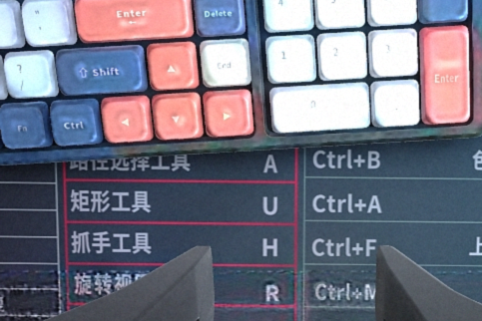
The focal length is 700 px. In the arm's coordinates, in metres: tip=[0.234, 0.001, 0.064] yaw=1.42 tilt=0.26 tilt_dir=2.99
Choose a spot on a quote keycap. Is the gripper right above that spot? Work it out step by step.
Quote keycap: at (42, 22)
Where the gripper would land: (307, 149)
Error right in the image ≈ -0.095 m
Error up in the image ≈ 0.050 m
Image right, in the arm's axes = (cos(yaw), sin(yaw)) = (cos(1.42), sin(1.42)) = (0.150, 0.989)
Image up, in the arm's axes = (-sin(yaw), cos(yaw)) = (-0.989, 0.150)
Move = error right × image right + error up × image up = -0.095 × (0.150, 0.989) + 0.050 × (-0.989, 0.150) = (-0.064, -0.086) m
Goal = tip + move = (0.234, 0.001) + (-0.064, -0.086) = (0.170, -0.085) m
Distance to move = √((-0.064)² + (-0.086)²) = 0.107 m
Lined up (within 0.02 m)? 0.107 ≥ 0.02, so no
